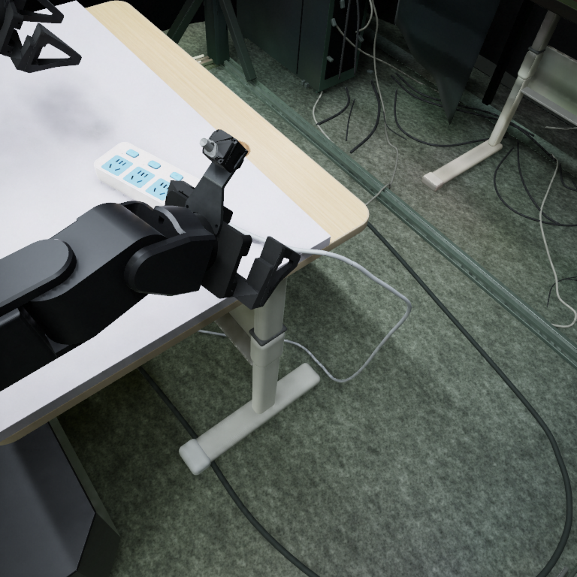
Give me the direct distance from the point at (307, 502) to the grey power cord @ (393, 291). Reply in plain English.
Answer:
From the point at (307, 502) to the grey power cord @ (393, 291) it is 59.1 cm.
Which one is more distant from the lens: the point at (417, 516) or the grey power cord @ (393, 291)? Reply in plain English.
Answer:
Ranking the point at (417, 516) and the grey power cord @ (393, 291) by depth, the farther comes out as the point at (417, 516).
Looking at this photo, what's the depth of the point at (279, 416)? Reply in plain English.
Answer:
In this image, the depth of the point at (279, 416) is roughly 125.9 cm.
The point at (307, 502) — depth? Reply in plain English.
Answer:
The distance from the camera to the point at (307, 502) is 114.8 cm.
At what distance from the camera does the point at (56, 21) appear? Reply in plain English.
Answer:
The point at (56, 21) lies at roughly 80.9 cm from the camera.
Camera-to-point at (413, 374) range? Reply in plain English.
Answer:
In this image, the depth of the point at (413, 374) is roughly 134.8 cm.
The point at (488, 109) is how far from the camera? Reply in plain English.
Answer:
The distance from the camera to the point at (488, 109) is 205.0 cm.
